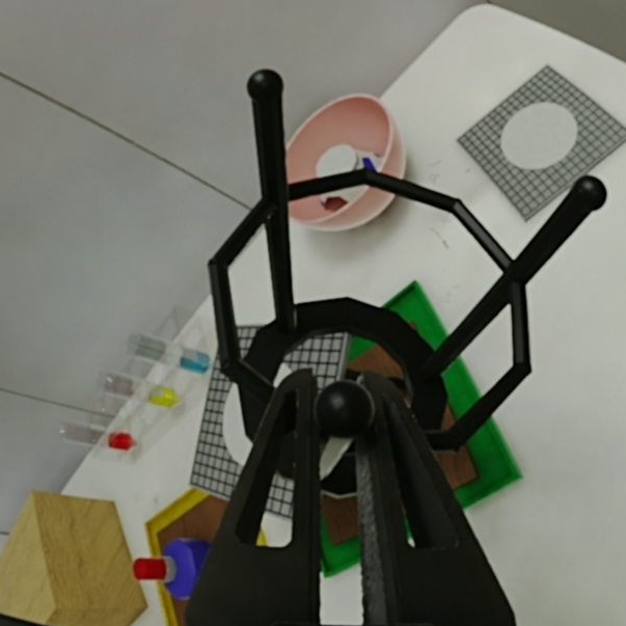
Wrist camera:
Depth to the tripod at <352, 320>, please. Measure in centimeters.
about 24.2 cm
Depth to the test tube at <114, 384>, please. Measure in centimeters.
about 56.3 cm
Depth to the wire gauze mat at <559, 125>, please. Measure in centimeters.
about 41.0 cm
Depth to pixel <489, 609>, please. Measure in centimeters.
about 6.1 cm
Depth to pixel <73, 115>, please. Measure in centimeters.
about 45.8 cm
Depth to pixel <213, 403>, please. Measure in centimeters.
about 37.5 cm
